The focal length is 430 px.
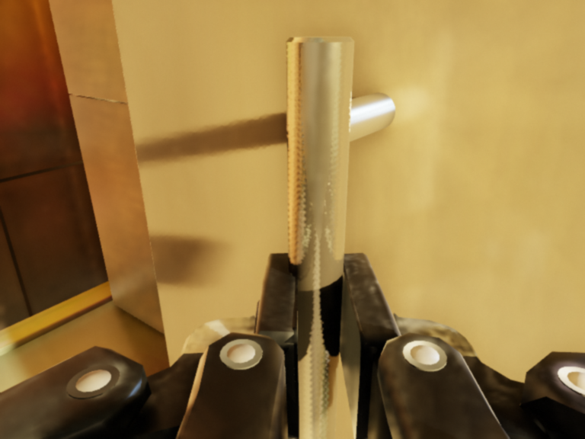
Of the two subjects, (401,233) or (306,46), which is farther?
(401,233)

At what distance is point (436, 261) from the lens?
10.1 cm

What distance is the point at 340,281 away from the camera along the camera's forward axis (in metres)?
0.090

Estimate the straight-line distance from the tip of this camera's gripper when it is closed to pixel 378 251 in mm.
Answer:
19

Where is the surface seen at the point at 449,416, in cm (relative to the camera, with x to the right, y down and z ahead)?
(1.7, 2.2, 4.8)

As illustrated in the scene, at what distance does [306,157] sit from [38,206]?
0.862m

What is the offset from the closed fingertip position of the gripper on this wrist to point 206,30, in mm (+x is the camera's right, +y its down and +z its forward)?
(-30, -70, 15)

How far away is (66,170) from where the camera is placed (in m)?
0.822

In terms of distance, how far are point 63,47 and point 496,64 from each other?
74.9 cm

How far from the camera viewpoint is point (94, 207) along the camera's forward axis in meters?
0.786

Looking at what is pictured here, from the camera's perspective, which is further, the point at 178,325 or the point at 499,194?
the point at 178,325

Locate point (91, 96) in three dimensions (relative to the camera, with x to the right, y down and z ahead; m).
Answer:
(-0.313, -0.191, 0.670)

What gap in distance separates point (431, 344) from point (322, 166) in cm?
3.4

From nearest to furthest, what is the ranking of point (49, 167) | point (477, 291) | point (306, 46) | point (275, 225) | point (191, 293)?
point (306, 46)
point (477, 291)
point (275, 225)
point (191, 293)
point (49, 167)

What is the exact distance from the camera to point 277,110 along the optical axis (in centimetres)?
11.5

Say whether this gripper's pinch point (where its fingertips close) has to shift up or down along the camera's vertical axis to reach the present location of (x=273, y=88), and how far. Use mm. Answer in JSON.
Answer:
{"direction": "up", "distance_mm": 51}

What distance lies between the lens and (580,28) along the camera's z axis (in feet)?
0.233

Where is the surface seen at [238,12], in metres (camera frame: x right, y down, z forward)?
(-0.014, -0.054, 0.112)

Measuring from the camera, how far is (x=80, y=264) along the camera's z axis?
2.927ft

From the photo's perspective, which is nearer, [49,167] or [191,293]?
[191,293]

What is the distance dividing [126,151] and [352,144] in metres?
0.626

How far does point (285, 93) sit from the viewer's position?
0.365 feet

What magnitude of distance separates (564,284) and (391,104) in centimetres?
5.1

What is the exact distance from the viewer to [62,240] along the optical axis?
0.850 metres

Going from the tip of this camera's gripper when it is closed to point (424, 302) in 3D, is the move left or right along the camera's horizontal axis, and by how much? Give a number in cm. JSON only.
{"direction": "right", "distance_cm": 2.7}

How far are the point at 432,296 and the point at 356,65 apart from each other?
0.057m

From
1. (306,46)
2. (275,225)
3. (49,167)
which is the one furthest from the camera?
(49,167)
